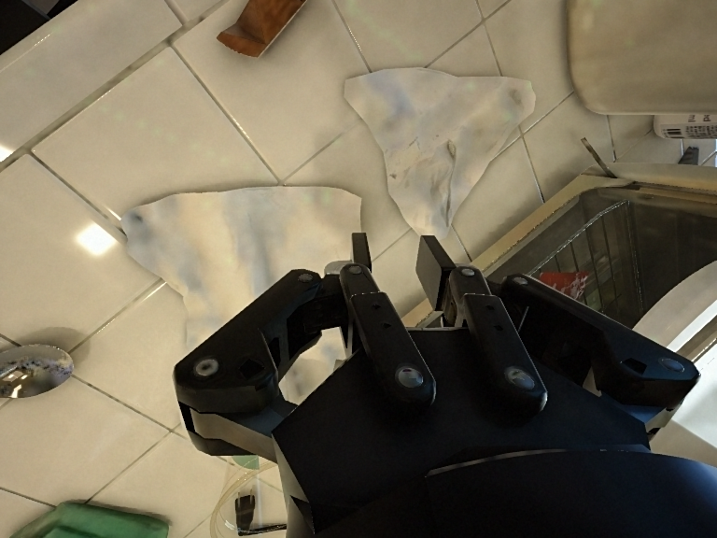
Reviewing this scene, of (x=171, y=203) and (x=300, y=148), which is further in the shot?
(x=300, y=148)

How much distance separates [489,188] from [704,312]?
8.05 inches

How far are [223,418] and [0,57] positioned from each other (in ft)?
0.853

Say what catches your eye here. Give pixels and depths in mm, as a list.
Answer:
- small white sheet [422, 109]: 280 mm
- metal utensil [21, 366]: 245 mm

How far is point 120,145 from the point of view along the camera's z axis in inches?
8.79

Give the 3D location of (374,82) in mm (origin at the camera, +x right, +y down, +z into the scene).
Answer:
(13, -147, 262)

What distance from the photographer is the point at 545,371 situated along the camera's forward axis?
8.9 cm

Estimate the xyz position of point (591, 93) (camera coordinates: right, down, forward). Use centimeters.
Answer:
(22.9, -17.2, 32.6)

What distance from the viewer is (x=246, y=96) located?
240 mm

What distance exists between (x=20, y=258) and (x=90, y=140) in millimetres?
93

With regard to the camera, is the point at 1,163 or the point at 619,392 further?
the point at 1,163

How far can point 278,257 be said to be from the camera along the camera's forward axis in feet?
0.937

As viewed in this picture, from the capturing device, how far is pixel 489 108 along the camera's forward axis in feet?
0.952

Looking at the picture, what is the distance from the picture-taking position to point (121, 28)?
0.203 meters

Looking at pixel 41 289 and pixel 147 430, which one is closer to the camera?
pixel 41 289

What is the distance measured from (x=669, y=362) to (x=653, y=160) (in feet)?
1.557

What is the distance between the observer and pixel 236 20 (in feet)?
0.731

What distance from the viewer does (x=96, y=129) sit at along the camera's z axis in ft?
0.708
